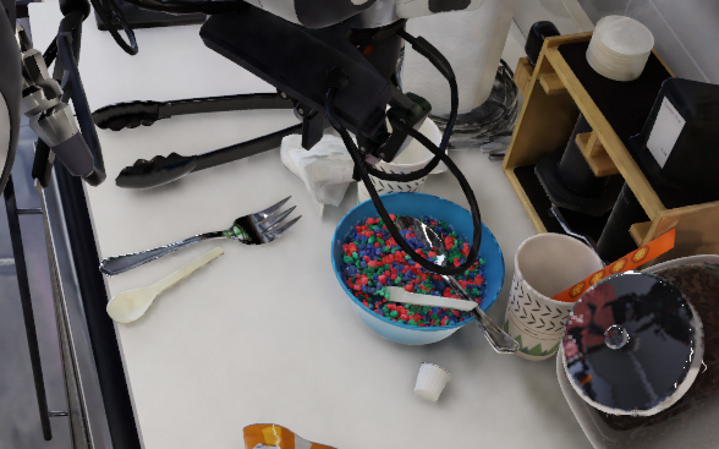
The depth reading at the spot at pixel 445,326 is 1072 mm.
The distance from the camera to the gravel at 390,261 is 1147 mm.
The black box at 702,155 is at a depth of 1021 mm.
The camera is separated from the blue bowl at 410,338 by 1108 mm.
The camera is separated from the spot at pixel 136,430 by 1100 mm.
